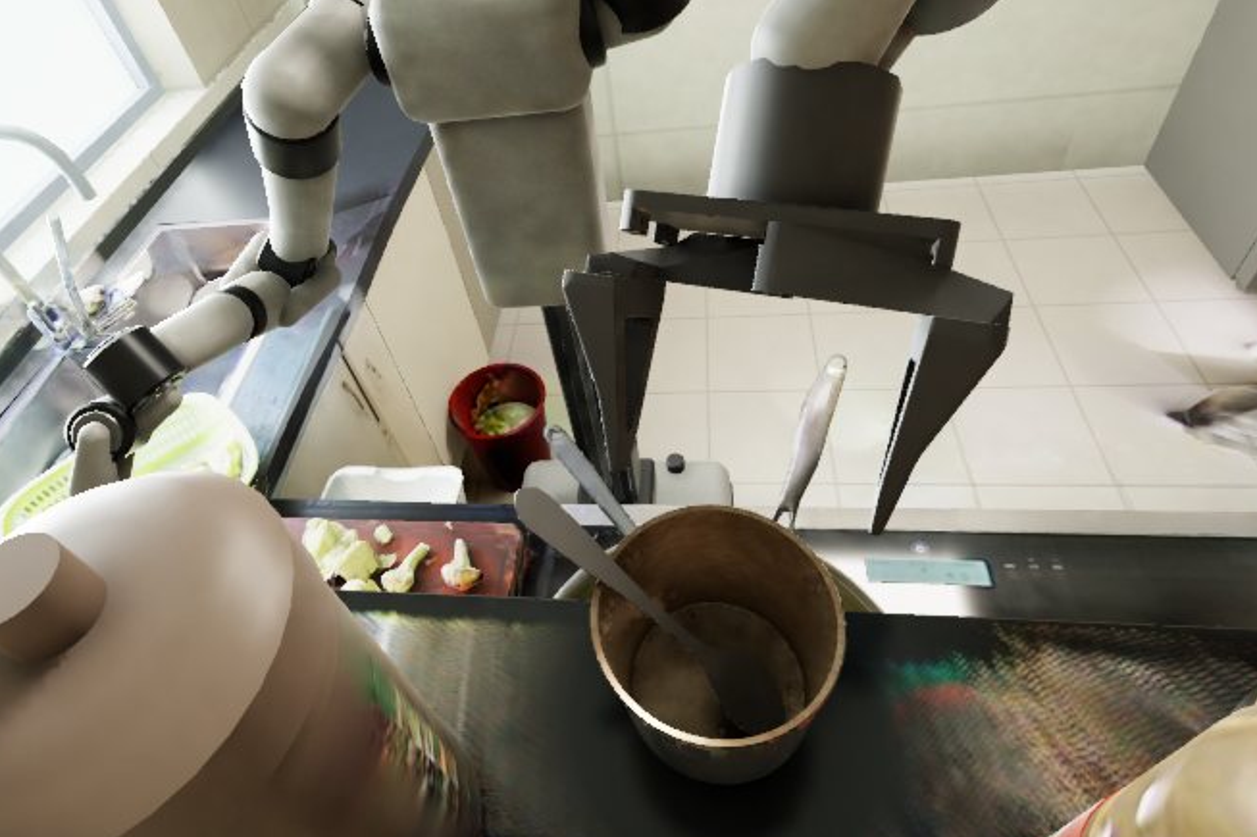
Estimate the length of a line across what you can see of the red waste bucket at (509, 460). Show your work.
Physical size ≈ 21.8 cm
Edges: (470, 448), (544, 397)
Size in the image = √((544 − 470)² + (448 − 397)²) = 90 px
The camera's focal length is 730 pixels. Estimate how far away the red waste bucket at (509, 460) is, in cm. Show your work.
Distance from the camera = focal length × physical size ÷ size in the image = 730 × 21.8 ÷ 90 = 176.8 cm
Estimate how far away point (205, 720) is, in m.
0.127
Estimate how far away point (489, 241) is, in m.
0.872
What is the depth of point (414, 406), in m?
1.590
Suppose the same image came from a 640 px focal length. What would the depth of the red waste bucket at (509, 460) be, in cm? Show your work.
Distance from the camera = focal length × physical size ÷ size in the image = 640 × 21.8 ÷ 90 = 155.0 cm
